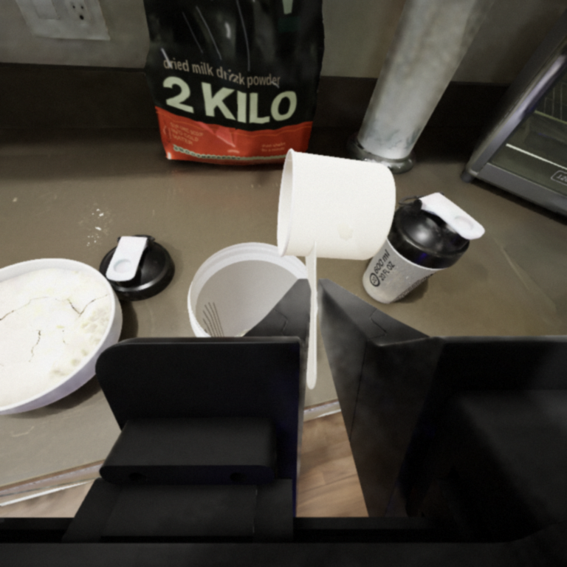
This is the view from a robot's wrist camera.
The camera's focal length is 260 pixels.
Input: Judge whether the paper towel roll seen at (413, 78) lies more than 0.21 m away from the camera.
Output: Yes.
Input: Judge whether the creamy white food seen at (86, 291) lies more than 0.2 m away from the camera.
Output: Yes.
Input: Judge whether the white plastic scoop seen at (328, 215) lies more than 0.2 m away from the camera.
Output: No.
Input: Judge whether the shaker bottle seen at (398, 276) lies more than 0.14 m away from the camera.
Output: Yes.
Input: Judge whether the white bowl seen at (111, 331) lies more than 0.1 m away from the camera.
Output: Yes.
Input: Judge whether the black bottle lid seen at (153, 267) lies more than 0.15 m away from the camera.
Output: Yes.
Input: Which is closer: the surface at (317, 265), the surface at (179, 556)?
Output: The surface at (179, 556).
